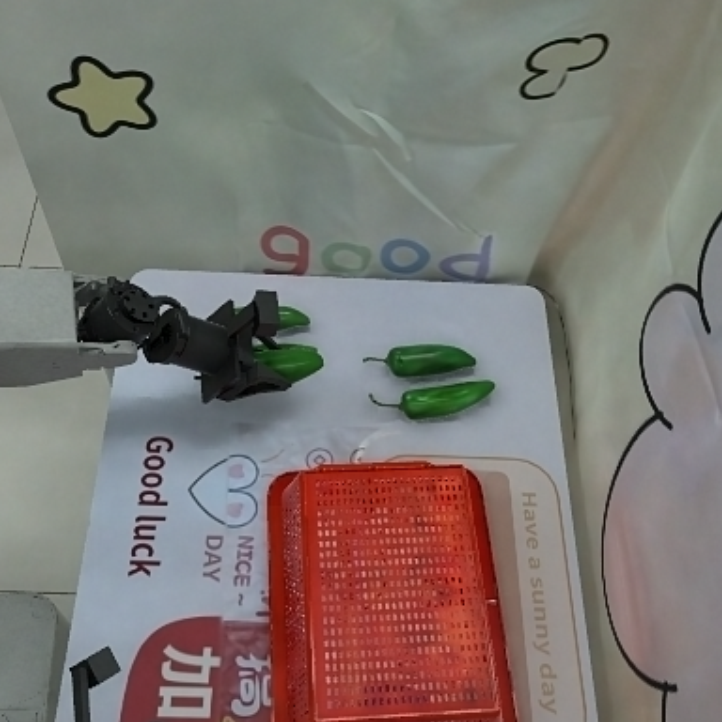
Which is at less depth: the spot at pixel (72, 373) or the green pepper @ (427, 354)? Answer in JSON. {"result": "spot at pixel (72, 373)"}
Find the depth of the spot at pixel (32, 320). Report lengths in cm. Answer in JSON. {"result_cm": 81.1}
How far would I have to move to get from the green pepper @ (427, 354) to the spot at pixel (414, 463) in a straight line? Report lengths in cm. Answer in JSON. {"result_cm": 14.7}
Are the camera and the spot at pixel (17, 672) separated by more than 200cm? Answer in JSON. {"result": false}
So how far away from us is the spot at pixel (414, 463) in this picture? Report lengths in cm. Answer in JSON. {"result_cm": 106.6}
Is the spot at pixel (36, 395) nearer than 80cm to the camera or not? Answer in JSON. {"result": false}
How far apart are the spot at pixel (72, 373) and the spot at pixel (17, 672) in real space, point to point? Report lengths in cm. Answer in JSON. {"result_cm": 76.5}
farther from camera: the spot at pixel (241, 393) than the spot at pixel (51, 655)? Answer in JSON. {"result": false}
